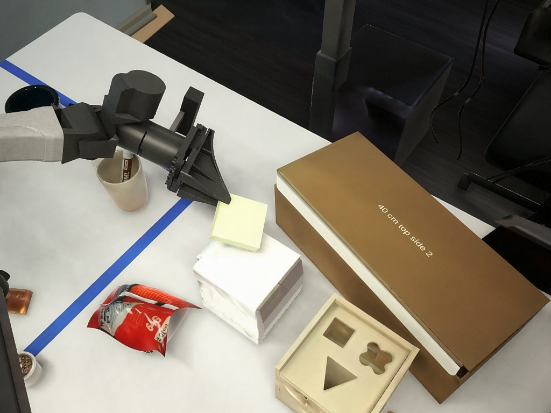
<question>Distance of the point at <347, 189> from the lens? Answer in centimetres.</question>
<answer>86.7 centimetres</answer>
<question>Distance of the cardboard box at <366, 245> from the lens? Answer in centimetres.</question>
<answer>79.9 centimetres</answer>
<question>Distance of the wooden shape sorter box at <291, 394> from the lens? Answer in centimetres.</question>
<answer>74.4 centimetres</answer>
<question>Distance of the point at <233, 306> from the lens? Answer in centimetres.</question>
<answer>80.6 centimetres</answer>
